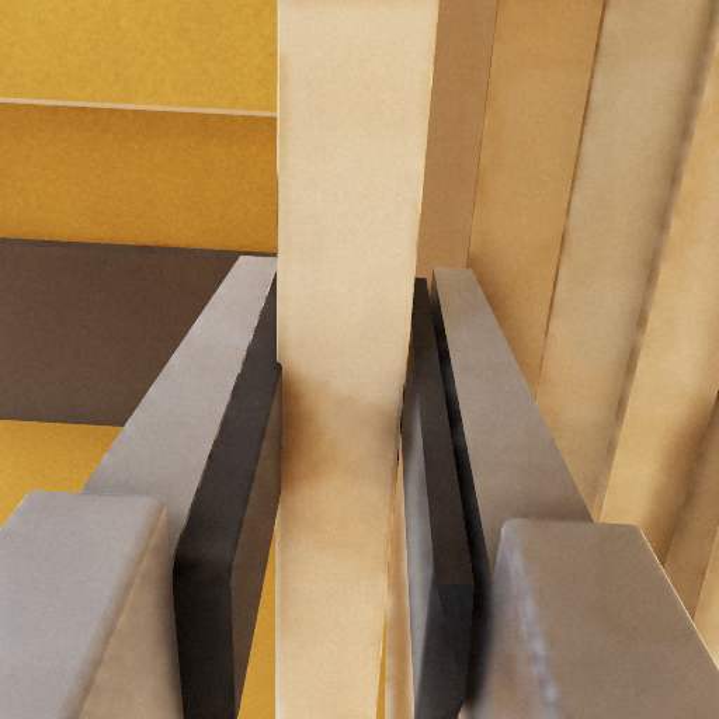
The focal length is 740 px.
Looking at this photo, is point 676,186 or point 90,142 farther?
point 90,142

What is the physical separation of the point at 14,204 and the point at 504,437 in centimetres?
54.3

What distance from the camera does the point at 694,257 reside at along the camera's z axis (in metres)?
0.081

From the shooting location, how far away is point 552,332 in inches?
3.49

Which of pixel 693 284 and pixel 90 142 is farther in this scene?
pixel 90 142

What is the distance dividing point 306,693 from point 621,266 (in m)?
0.057

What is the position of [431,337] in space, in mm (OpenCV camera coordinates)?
(6, -2, 64)

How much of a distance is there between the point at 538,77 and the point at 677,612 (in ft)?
0.197

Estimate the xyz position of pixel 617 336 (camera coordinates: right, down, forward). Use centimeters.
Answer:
(3.1, -0.3, 8.9)

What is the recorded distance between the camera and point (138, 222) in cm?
52.9

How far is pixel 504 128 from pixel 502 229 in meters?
0.011

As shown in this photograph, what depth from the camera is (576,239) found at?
83 mm

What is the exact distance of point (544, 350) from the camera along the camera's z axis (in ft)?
0.295

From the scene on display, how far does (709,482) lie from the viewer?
0.090 meters

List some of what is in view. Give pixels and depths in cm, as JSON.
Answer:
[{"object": "tan panel", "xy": [325, 284], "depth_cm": 5.5}, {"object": "wooden board", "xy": [600, 256], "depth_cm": 8.4}]

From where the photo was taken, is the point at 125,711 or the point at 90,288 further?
the point at 90,288

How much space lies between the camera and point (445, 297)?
0.071 metres

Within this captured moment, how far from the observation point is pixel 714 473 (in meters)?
0.089
